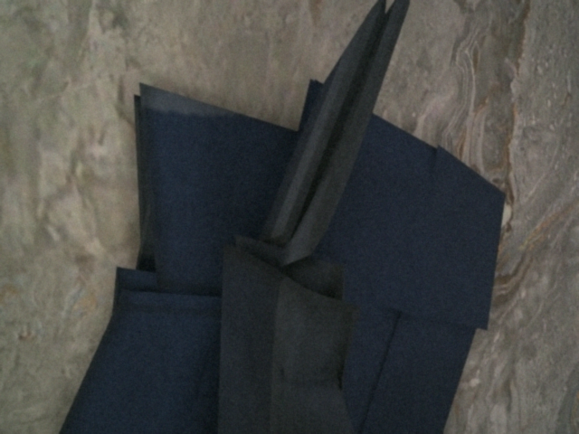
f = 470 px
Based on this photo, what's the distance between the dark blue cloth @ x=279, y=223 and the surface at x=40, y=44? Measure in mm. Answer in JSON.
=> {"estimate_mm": 120}
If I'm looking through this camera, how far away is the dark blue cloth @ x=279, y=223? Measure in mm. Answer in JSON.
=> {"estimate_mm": 135}
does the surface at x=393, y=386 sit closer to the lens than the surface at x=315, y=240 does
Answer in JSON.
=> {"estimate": false}
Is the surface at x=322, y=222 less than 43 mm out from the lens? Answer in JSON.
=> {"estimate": false}
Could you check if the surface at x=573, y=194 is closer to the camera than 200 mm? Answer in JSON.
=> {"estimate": false}
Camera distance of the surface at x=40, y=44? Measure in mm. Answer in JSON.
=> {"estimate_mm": 176}
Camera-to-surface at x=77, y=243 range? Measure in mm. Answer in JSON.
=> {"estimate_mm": 185}
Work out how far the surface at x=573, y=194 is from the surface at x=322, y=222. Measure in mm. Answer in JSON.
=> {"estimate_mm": 283}
